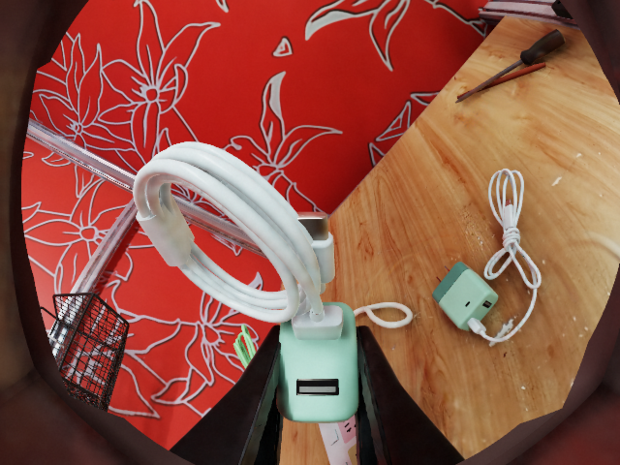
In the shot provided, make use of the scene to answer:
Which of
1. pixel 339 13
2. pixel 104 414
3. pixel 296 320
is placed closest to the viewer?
pixel 104 414

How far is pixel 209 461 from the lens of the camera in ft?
0.140

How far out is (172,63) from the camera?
17.86 inches

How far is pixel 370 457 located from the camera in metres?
0.074

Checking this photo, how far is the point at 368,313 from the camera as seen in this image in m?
0.308

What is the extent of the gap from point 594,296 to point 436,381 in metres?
0.152

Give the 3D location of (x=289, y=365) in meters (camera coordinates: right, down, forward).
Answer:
(-0.006, 0.041, 0.083)

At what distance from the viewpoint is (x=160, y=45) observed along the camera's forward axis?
1.396 ft

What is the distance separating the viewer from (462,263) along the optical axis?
0.742 ft

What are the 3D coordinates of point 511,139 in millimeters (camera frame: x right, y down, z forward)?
(215, -100, 249)

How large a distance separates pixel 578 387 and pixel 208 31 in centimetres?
58.9

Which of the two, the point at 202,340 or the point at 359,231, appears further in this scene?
the point at 202,340

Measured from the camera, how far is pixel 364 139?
22.41 inches

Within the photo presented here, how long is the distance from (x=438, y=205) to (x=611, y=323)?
1.126 ft

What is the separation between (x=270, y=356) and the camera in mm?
81

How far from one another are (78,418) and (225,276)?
0.275 ft

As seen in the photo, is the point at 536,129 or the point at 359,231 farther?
the point at 359,231

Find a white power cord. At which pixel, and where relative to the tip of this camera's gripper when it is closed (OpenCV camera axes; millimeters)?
(383, 305), offset (82, 46, 223)

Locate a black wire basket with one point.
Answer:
(108, 306)
